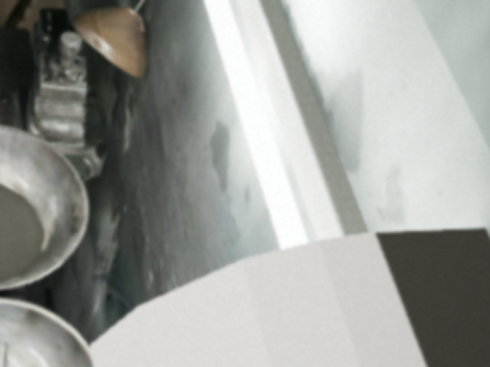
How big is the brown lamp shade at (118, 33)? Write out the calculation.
True size ≈ 11.9 cm
Endpoints: (94, 10), (146, 61)
Apparent size = √((146 − 94)² + (61 − 10)²) = 73 px
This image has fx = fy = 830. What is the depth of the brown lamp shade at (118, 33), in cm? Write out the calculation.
Distance from the camera = focal length × true size / apparent size = 830 × 11.9 / 73 = 135.3 cm
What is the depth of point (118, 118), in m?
1.620
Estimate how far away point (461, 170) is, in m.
0.637
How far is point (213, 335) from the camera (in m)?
0.558
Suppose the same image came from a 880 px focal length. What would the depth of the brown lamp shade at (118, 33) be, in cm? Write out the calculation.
Distance from the camera = focal length × true size / apparent size = 880 × 11.9 / 73 = 143.5 cm
